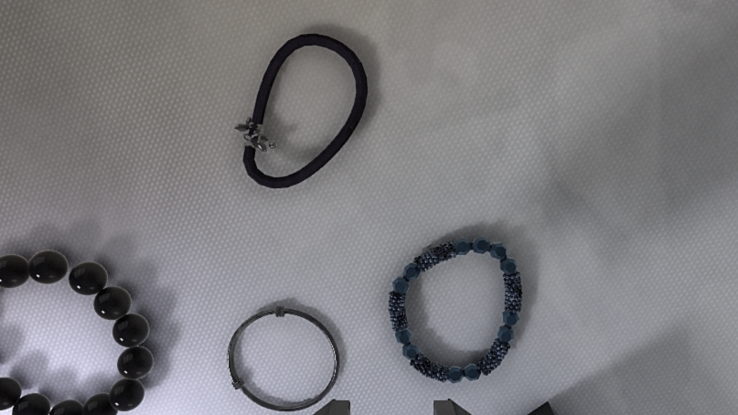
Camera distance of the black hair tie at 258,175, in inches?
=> ~8.3 inches.
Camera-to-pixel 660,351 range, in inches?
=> ~8.9 inches.
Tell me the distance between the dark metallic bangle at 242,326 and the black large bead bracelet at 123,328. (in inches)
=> ~2.0 inches.
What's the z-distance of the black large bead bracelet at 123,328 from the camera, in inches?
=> ~8.8 inches.
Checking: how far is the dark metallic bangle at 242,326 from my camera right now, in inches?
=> ~9.1 inches.
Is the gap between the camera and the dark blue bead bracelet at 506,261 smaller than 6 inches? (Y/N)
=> N.
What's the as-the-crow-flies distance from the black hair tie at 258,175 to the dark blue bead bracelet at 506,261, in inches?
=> ~4.3 inches.
